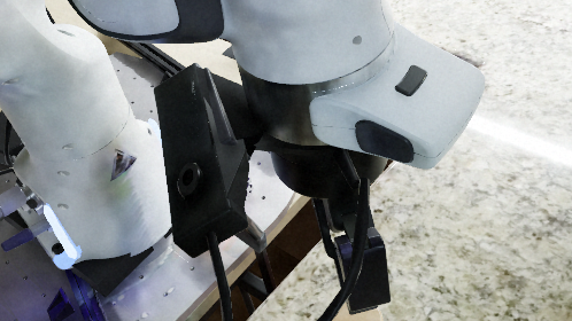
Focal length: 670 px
How far apart, point to point, are the spot at column 476, row 167 and the spot at column 512, row 80? Use cm. Answer in JSON.
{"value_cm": 14.4}
Could you check if the spot at column 139, row 44 is closer to the camera than 200 centimetres? Answer in JSON.
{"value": true}
Checking: how far is the spot at column 137, row 12 from my camera right now? Use cm. Answer in JSON.
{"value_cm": 32.5}
Is the camera closer to the spot at column 476, row 167 than to the spot at column 185, row 114? Answer in JSON.
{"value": false}
